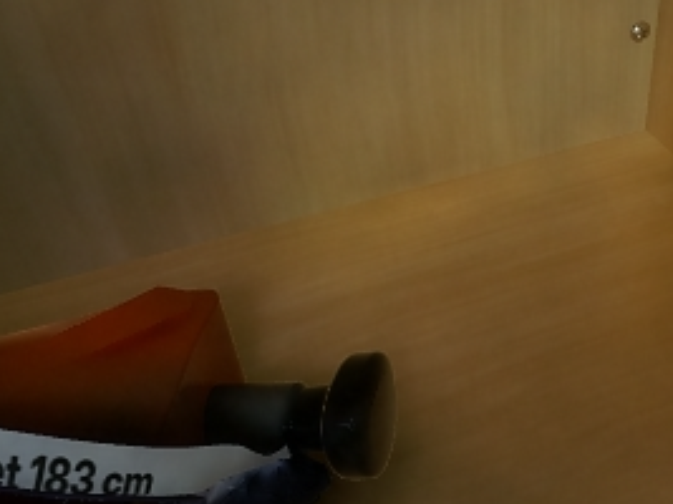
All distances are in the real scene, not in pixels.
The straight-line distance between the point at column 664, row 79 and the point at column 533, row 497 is twenty-one centimetres.
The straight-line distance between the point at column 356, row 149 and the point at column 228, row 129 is five centimetres.
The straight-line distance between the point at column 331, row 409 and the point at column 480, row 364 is eight centimetres.
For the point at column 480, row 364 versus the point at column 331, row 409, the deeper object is the point at column 480, row 364.
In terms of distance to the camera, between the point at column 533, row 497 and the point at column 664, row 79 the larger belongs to the point at column 664, row 79.
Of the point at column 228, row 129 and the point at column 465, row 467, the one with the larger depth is the point at column 228, row 129.
